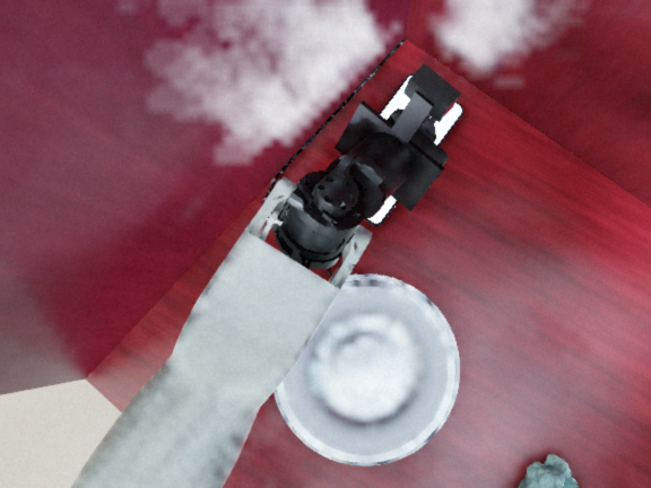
<question>farther from camera: pixel (94, 453) or pixel (312, 381)?</question>
<answer>Pixel (312, 381)</answer>
<question>Is pixel (240, 331) at a shallower depth than pixel (418, 407)? Write 1 for yes and 0 for no.</question>
<answer>1</answer>
<question>Determine whether pixel (335, 296) is located at a distance greater than 20 cm from the camera. Write 1 for yes and 0 for no.</question>
<answer>1</answer>
